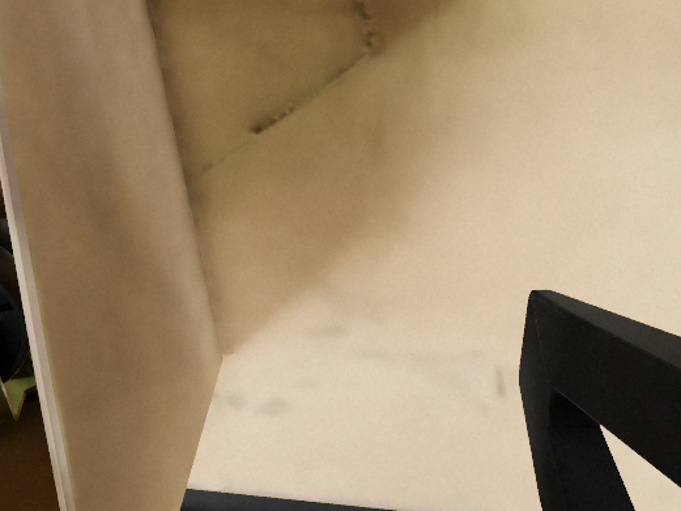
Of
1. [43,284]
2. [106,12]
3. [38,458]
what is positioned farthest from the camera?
[38,458]

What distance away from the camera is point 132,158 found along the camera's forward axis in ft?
0.730

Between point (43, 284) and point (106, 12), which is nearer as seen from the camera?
point (43, 284)

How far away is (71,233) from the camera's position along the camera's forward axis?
0.562ft

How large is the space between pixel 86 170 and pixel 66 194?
0.016 metres

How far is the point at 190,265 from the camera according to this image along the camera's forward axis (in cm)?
26.7

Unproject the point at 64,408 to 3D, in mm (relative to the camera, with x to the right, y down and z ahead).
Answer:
(-45, 25, 159)

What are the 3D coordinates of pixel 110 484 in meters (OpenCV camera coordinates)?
(-0.042, 0.042, 0.178)

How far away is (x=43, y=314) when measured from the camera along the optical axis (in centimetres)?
15.4

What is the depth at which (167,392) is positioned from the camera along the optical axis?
0.744 feet

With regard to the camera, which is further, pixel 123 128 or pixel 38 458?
pixel 38 458

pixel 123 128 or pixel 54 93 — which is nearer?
pixel 54 93

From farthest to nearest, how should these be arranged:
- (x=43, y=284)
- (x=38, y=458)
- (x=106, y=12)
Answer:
(x=38, y=458), (x=106, y=12), (x=43, y=284)

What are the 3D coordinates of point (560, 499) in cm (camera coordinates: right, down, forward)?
(2.5, 2.8, 11.2)

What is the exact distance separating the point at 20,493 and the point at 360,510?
3.085 feet

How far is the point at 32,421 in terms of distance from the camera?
10.88 inches

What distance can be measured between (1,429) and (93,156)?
12.0 centimetres

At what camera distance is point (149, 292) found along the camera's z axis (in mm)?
222

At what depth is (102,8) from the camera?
0.213 m

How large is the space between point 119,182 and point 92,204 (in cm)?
2.3

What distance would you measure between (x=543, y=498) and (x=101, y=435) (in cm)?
8.9

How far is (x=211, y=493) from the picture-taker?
3.710 ft

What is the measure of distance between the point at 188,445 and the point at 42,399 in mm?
89
